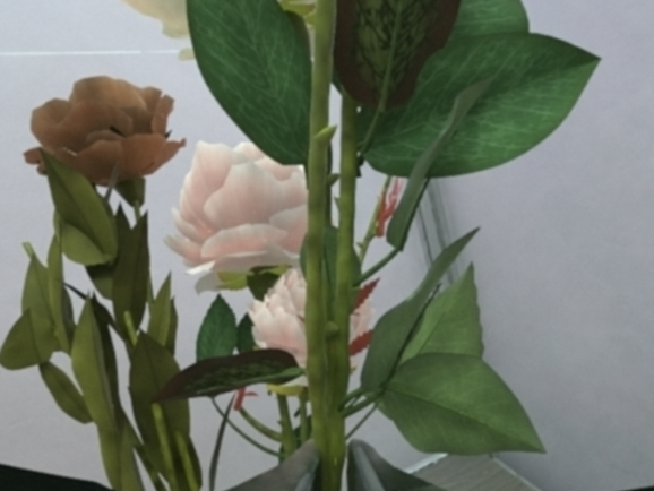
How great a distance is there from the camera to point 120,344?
440mm

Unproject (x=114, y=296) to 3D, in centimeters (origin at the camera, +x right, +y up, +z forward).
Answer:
(-7.2, -1.7, 13.5)

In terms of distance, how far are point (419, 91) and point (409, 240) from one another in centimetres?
48.1

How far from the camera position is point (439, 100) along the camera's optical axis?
0.078m

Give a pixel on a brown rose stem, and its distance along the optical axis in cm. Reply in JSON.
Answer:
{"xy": [131, 132], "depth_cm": 15.1}

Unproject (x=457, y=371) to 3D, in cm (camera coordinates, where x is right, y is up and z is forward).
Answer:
(2.7, -2.6, 8.0)

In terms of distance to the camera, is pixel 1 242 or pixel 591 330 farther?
pixel 1 242

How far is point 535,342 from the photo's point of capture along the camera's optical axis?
1.416 feet

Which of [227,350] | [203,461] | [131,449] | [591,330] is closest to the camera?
[131,449]

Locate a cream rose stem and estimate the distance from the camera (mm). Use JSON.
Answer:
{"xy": [428, 46], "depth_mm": 72}

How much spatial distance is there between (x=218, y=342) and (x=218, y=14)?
0.140 m

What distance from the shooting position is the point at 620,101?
0.286m

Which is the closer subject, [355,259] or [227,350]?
[355,259]

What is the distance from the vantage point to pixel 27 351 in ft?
0.442

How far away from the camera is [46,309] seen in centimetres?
14.5

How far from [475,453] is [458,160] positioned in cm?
6.1

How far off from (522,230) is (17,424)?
560 millimetres

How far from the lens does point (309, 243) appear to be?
0.231 ft

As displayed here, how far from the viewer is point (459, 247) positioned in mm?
70
